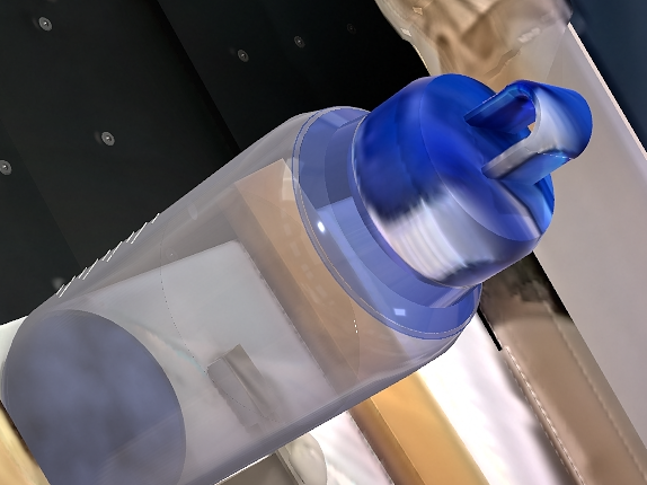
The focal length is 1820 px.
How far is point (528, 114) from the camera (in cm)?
61.2
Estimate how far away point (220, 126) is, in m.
1.091
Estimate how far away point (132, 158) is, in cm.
102.8
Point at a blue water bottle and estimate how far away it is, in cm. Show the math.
Location: (298, 264)
Edges: (156, 216), (300, 436)
Size in pixels = √((300 − 156)² + (436 − 216)²) = 263 px
True size ≈ 9.8 cm
Depth = focal length × true size / size in pixels = 1820 × 9.8 / 263 = 67.8 cm
